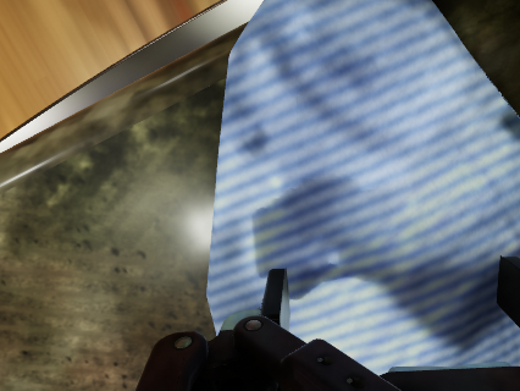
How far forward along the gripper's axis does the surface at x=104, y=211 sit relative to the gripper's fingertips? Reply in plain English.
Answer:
About 14 mm, forward only.
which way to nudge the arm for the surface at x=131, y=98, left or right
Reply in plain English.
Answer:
I'd say left.
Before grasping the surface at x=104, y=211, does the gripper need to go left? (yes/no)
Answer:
yes
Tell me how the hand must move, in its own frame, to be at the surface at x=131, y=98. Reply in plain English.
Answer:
You'd move 112 mm to the left, 74 mm up and 17 mm forward.
